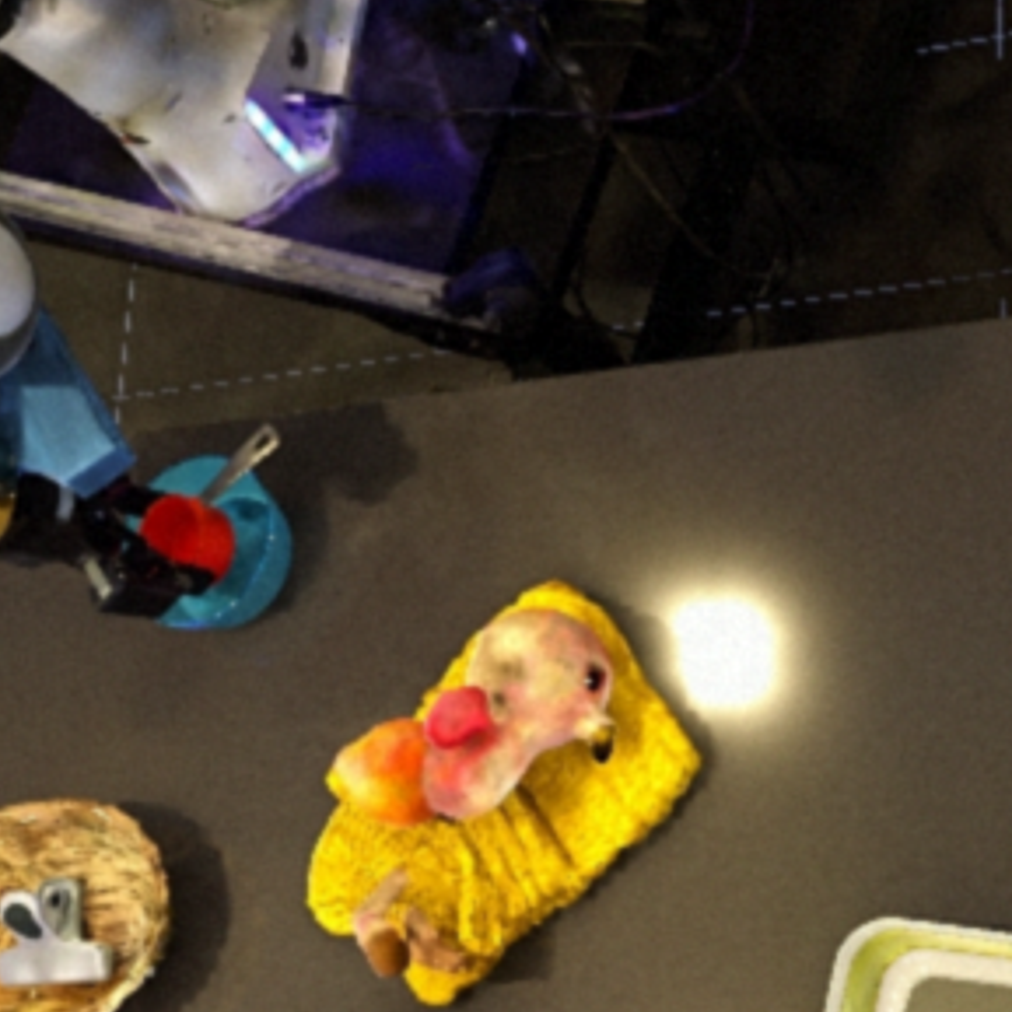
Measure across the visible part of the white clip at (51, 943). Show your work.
True size ≈ 7.3 cm
Opposite edges: (47, 879), (54, 983)
Size in the image = √((54 − 47)² + (983 − 879)²) = 104 px
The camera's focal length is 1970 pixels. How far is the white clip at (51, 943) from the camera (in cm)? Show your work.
Distance = focal length × true size ÷ size in the image = 1970 × 7.3 ÷ 104 = 138.3 cm
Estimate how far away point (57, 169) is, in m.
1.60
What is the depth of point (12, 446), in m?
1.16
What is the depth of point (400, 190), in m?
1.49
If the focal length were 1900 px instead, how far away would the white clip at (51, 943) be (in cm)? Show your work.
Distance = focal length × true size ÷ size in the image = 1900 × 7.3 ÷ 104 = 133.4 cm
